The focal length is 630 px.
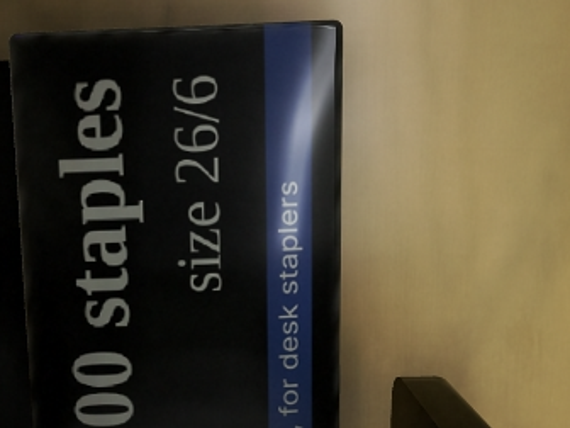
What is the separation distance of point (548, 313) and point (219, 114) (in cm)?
7.4

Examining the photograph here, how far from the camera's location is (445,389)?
0.081 metres

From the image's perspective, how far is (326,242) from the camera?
0.080 m

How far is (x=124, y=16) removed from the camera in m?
0.102

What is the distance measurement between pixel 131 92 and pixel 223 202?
1.7cm

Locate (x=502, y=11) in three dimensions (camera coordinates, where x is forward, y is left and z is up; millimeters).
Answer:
(110, -36, 33)

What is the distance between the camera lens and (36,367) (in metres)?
0.078

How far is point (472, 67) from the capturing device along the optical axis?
0.110 meters

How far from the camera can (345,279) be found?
0.368ft

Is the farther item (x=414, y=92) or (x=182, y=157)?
(x=414, y=92)

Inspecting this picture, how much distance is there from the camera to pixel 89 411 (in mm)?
79

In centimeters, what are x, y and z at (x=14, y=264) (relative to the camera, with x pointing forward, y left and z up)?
(10.3, 4.6, -0.8)

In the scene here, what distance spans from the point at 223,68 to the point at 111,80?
0.045ft

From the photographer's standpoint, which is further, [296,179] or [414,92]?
[414,92]

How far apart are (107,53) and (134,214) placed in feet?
0.065

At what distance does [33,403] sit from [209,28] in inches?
2.08

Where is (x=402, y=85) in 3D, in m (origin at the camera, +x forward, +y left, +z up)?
(0.109, -0.019, 0.021)

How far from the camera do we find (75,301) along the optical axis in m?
0.077

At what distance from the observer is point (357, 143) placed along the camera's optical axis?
0.359 ft

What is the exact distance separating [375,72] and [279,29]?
0.036 m
